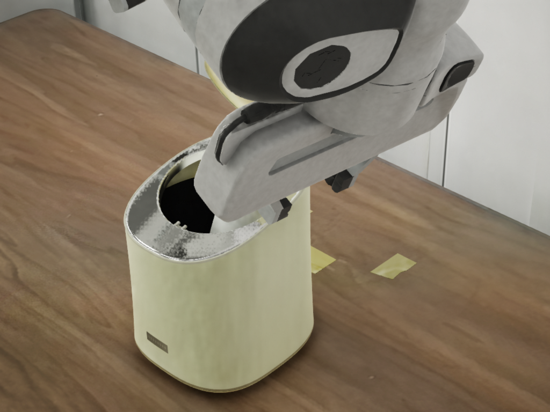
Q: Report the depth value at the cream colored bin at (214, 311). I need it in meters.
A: 0.861
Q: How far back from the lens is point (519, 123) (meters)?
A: 1.176
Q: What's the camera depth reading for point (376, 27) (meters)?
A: 0.580
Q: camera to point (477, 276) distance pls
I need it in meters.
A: 1.035
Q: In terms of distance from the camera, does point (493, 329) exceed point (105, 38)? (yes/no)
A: no
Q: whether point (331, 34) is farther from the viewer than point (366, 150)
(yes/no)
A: no
